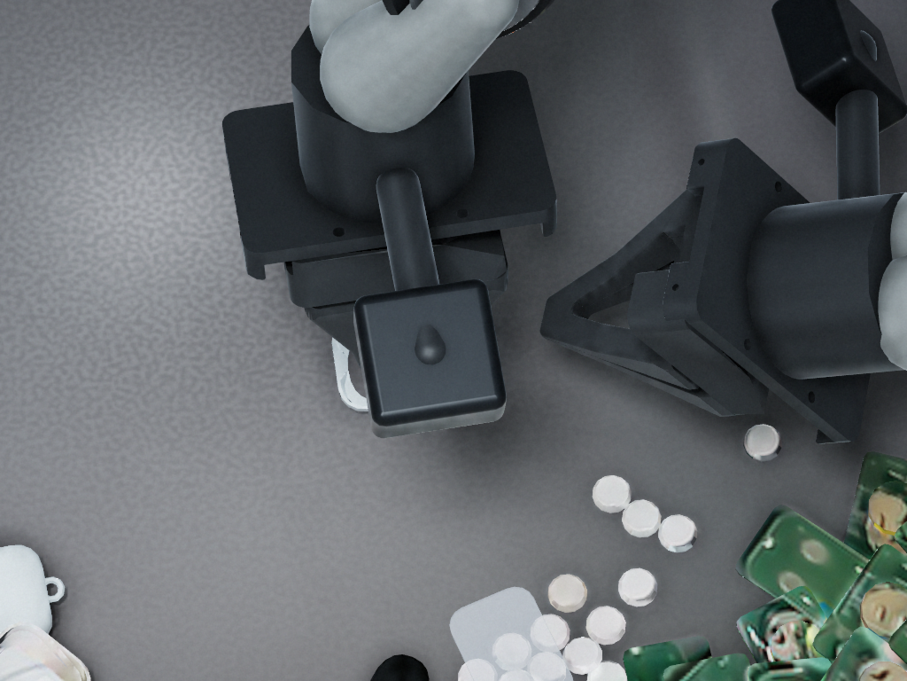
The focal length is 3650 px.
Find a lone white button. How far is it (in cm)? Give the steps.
Position in the image: (755, 445)
Edges: (748, 429), (776, 456)
Apparent size = √((776 − 748)² + (456 − 429)²) = 39 px
Actual size ≈ 1.4 cm
Distance = focal length × actual size ÷ apparent size = 3650 × 1.4 ÷ 39 = 131.0 cm
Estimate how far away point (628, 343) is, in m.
1.203
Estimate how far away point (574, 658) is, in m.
1.249
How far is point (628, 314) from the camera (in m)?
1.162
